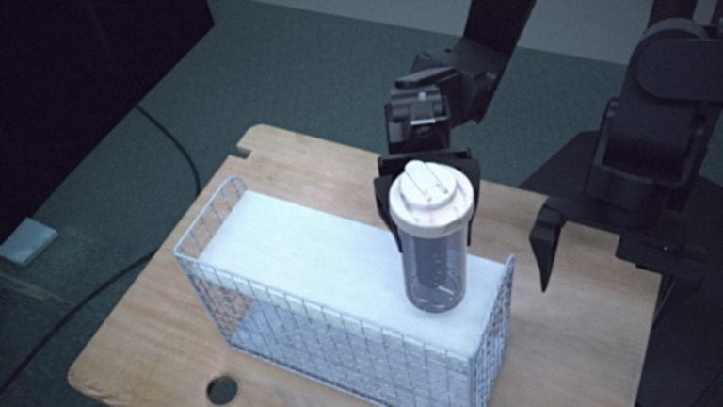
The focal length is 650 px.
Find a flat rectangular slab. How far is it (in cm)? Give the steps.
Position in the image: (29, 240)
Opposite edges: (8, 259), (43, 225)
Apparent span = sqrt((43 - 8)^2 + (259 - 225)^2) = 49 px
True span: about 14.8 cm
Depth = focal length * true span / apparent span = 650 * 14.8 / 49 = 196.3 cm
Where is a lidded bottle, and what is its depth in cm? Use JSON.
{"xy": [434, 265], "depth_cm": 66.7}
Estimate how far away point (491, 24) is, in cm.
101.0
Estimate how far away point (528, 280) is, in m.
1.02
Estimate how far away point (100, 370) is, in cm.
102.0
